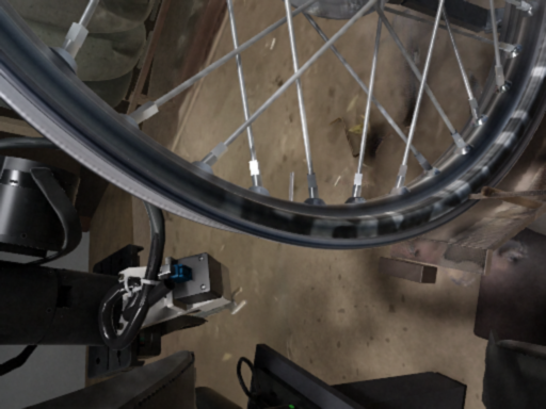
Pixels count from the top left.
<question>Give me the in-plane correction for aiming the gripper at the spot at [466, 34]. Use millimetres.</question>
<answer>151 mm to the right and 125 mm up, roughly.</answer>
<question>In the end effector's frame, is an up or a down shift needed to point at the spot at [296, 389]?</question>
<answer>In the tool frame, pointing straight at the spot at [296, 389] requires the gripper to move down.</answer>
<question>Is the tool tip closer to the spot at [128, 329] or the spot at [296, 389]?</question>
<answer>closer: the spot at [128, 329]</answer>
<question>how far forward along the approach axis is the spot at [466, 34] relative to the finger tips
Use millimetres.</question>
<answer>Roughly 300 mm.</answer>
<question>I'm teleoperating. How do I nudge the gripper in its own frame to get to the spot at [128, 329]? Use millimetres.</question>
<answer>The fingertips will meet the spot at [128, 329] after a gripper-frame move of 113 mm to the left, 92 mm down and 203 mm forward.</answer>
